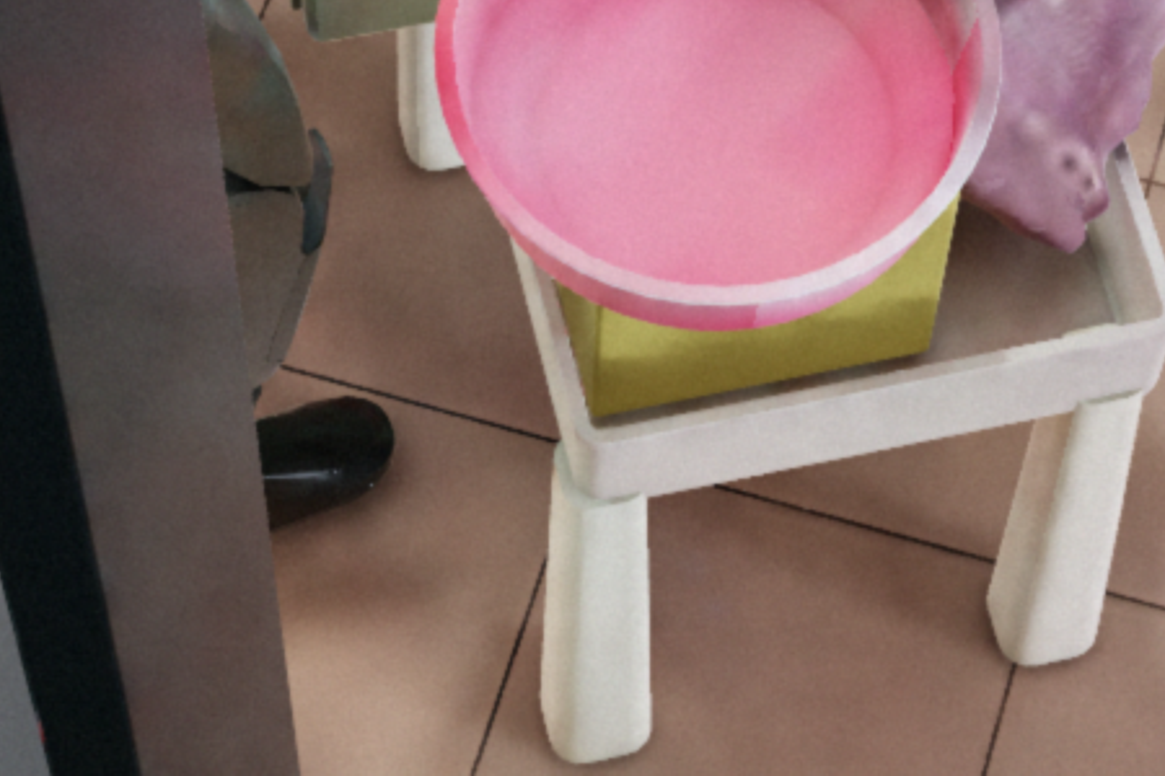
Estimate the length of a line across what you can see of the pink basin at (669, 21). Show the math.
Actual size ≈ 27.9 cm
Edge pixels: (437, 87), (999, 87)
Apparent size = 999 - 437 = 562 px
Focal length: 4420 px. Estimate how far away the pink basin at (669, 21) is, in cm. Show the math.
Distance from the camera = focal length * actual size / apparent size = 4420 * 27.9 / 562 = 219.4 cm
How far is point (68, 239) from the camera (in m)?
1.175
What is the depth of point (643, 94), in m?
2.286
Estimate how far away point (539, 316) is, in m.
2.412
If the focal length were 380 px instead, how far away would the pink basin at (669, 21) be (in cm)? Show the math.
Distance from the camera = focal length * actual size / apparent size = 380 * 27.9 / 562 = 18.9 cm
